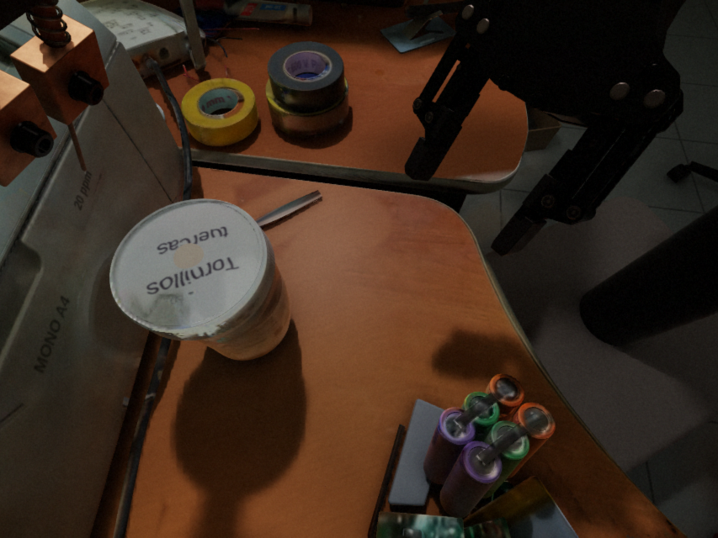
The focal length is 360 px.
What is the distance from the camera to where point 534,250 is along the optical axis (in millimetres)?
813

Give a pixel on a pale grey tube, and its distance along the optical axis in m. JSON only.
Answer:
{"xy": [272, 13], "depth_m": 0.401}

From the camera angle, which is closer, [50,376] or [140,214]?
[50,376]

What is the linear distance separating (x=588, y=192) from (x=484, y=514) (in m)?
0.184

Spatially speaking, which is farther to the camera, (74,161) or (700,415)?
(700,415)

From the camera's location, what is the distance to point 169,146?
10.90 inches

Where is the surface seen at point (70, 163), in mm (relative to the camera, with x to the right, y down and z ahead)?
(-144, -53, 180)

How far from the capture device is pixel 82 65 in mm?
115

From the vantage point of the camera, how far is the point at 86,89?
115 mm

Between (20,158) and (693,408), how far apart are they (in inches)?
37.82

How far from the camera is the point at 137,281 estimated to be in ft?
0.583

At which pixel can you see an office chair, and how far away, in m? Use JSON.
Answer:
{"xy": [678, 174], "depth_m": 1.195}

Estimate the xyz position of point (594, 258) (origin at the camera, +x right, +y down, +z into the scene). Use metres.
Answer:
(0.531, -0.024, 0.805)

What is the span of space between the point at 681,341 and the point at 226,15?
3.168 ft

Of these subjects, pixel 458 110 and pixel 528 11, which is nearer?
pixel 528 11

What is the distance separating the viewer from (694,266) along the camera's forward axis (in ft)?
1.626

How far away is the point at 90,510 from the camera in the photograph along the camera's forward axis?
0.208m

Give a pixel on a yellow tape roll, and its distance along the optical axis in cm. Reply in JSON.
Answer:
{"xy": [221, 92], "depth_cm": 33.7}

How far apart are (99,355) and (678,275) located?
27.21 inches

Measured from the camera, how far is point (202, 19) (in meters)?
0.401
